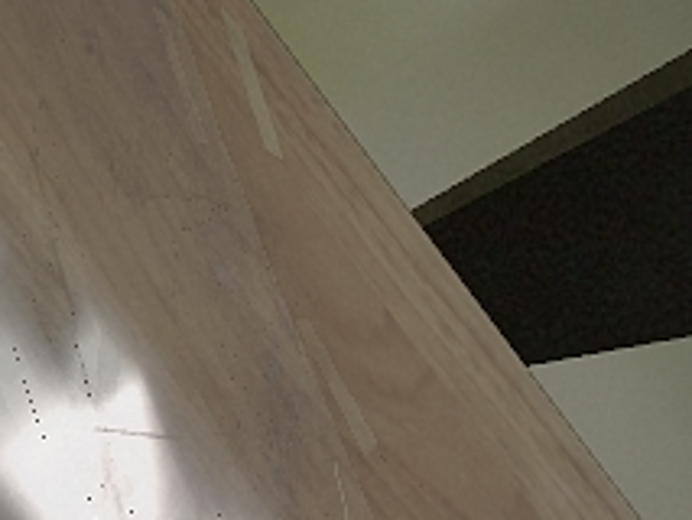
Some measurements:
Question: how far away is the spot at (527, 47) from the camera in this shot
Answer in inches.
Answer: 65.3 in

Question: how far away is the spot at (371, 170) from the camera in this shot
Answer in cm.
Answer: 27.9 cm

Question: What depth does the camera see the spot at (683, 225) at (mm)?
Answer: 511 mm

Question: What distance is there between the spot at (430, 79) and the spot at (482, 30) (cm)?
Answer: 16.7 cm

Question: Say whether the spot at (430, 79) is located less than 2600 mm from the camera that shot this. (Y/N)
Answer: Y

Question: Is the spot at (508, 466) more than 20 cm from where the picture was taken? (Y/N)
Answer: Y

